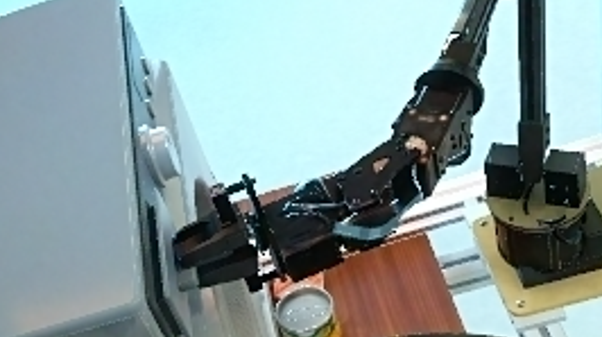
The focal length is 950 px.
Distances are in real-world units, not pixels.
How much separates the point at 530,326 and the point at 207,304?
17.35 inches

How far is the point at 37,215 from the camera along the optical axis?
0.622m

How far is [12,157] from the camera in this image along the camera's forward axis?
675mm

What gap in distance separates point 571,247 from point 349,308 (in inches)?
10.34

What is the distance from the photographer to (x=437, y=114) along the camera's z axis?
2.160ft

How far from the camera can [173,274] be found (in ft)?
2.024

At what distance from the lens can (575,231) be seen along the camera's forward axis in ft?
3.261

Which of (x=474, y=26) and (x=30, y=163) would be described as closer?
(x=30, y=163)

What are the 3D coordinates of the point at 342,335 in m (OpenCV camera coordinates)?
(0.047, 0.192, 1.102)

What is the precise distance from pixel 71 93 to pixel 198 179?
0.199 metres

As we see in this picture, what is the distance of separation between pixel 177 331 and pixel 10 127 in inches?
8.41

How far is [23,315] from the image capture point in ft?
1.835

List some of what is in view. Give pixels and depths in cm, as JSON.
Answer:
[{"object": "container", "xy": [306, 317], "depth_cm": 107.4}, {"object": "washing machine dial", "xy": [159, 148], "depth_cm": 70.6}]

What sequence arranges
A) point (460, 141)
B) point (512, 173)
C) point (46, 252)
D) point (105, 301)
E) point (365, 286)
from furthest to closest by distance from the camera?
point (365, 286)
point (512, 173)
point (460, 141)
point (46, 252)
point (105, 301)

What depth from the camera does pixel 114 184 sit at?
0.627 meters

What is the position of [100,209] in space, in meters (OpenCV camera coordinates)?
(-0.131, 0.027, 0.612)

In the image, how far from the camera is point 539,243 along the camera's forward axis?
987 mm

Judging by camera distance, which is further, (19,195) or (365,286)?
(365,286)
